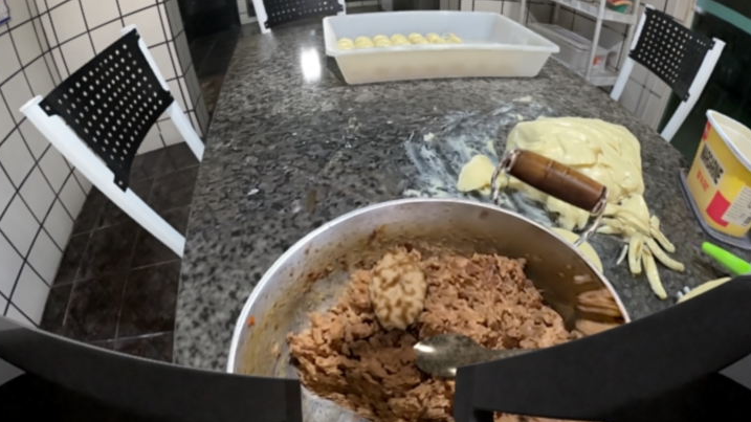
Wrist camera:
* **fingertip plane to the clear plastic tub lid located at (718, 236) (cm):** 16.8
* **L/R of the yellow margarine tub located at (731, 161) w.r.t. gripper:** right
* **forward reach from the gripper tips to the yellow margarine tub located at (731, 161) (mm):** 128
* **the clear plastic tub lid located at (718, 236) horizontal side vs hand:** right
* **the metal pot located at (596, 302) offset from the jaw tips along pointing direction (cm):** 7.2
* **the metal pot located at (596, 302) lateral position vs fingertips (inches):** 4.6 to the right
